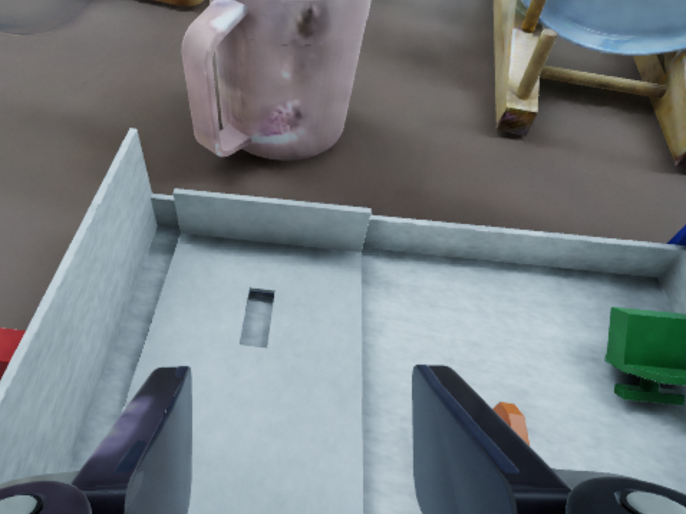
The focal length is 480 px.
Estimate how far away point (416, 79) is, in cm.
34.1
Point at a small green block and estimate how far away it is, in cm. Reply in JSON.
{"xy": [647, 342], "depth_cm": 17.4}
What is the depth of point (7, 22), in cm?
37.8
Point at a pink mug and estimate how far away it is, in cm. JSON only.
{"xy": [293, 71], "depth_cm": 23.0}
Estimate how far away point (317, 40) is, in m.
0.220
